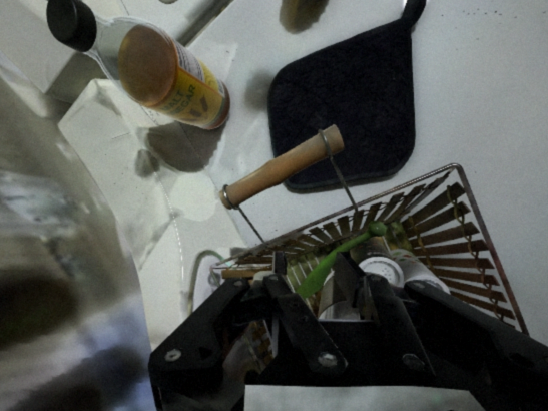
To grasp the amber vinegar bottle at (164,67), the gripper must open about 2.7 inches.
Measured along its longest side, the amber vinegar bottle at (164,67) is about 6.4 inches.
